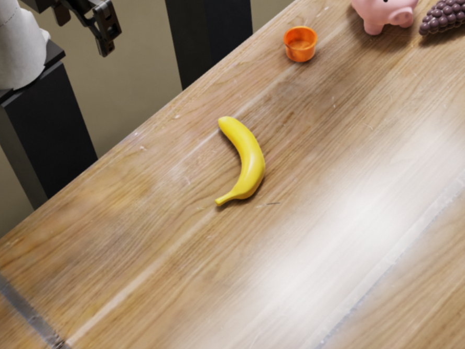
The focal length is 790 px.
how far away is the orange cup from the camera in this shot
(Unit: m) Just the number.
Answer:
1.4
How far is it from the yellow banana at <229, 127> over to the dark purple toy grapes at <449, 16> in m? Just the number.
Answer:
0.4
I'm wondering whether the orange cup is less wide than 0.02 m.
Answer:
No.
